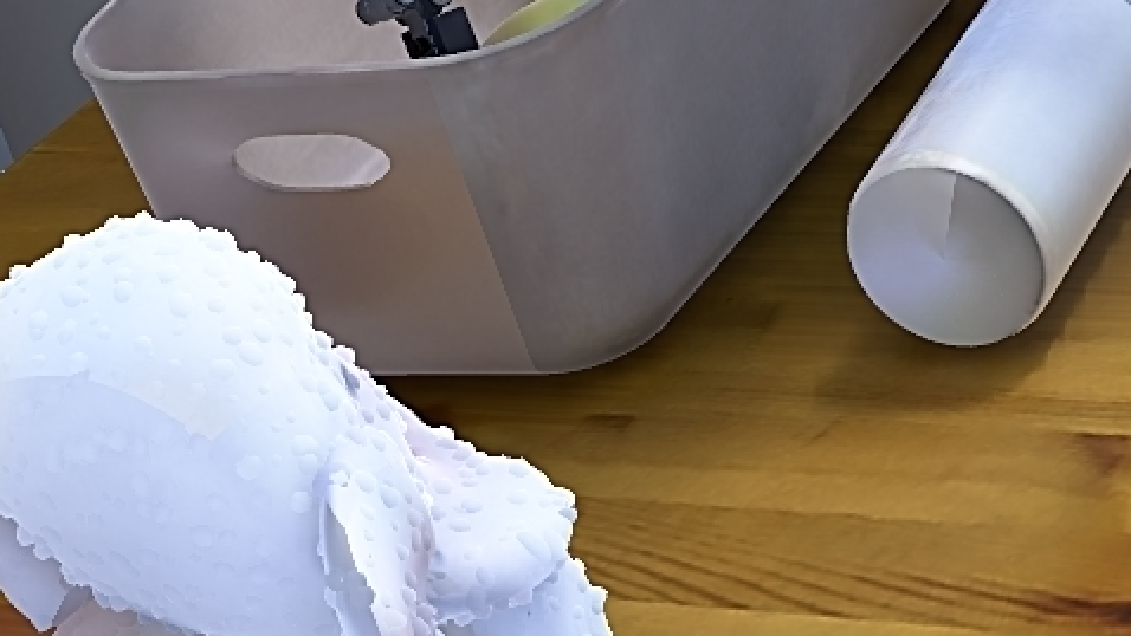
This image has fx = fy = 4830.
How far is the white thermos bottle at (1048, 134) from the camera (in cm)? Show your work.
Real span ≈ 6.5 cm
Edges: (942, 64), (1121, 183)
Span in pixels = √((1121 − 942)² + (183 − 64)²) = 215 px
Distance from the camera = focal length × real span / span in pixels = 4830 × 6.5 / 215 = 146.0 cm
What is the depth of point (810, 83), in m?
1.589
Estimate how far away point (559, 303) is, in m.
1.499
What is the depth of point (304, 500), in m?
1.121
